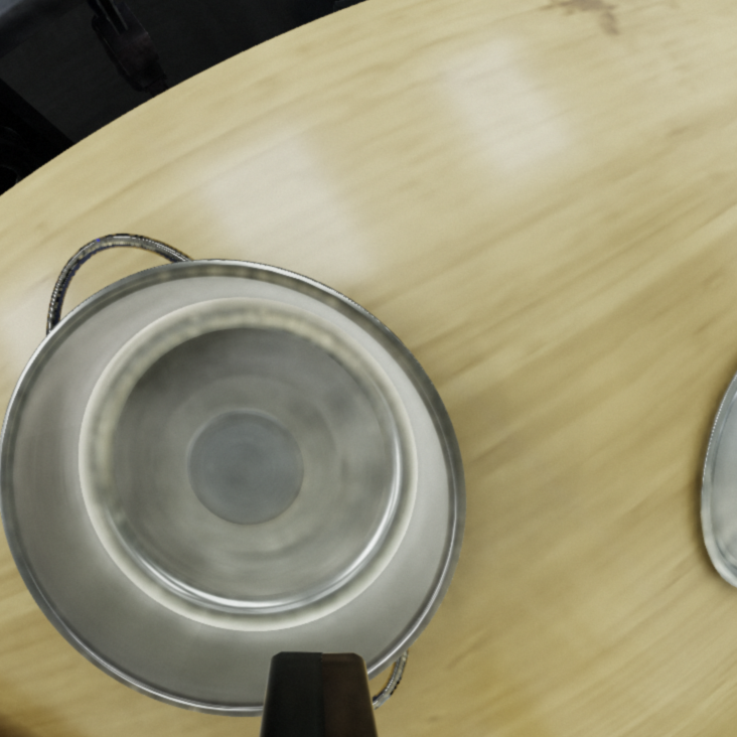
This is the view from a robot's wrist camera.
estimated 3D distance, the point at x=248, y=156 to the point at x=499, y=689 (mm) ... 227
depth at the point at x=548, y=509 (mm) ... 182
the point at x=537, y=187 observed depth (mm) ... 179
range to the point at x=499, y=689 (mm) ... 182
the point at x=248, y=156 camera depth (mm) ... 170
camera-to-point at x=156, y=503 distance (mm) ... 168
